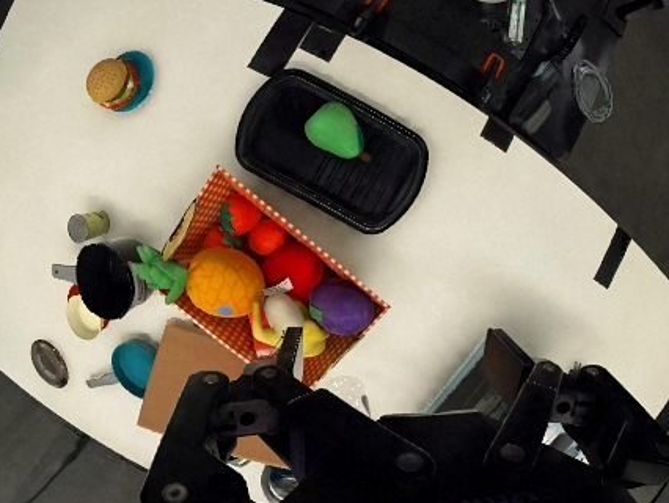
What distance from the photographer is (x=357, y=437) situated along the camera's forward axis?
74 millimetres

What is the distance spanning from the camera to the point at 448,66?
49.6 cm

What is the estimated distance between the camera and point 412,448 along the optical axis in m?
0.069

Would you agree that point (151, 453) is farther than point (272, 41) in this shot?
Yes

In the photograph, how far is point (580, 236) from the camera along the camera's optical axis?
0.509 metres

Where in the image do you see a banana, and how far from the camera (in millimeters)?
(292, 315), 418 millimeters

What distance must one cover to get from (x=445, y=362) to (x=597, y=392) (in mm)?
490

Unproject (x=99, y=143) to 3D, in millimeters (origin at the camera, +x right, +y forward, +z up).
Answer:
(-377, 472, 178)

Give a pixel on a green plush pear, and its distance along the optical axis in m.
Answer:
(339,140), 0.423 m

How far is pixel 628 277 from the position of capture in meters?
0.526

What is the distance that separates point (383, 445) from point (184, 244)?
424mm

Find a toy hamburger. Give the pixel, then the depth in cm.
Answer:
[116, 88], 40.3 cm

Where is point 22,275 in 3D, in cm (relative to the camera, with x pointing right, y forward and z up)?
(-61.8, 51.6, -3.6)

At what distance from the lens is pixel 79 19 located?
1.379 ft

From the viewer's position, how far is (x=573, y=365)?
0.562m

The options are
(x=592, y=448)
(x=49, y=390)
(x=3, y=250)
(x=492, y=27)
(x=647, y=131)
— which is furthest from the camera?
(x=647, y=131)

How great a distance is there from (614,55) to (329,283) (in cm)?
173.2

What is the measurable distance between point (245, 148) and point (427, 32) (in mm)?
341

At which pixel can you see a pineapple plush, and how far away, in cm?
[223,280], 39.3 cm

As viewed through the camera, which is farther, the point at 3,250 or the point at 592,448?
the point at 3,250

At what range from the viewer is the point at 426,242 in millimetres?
511
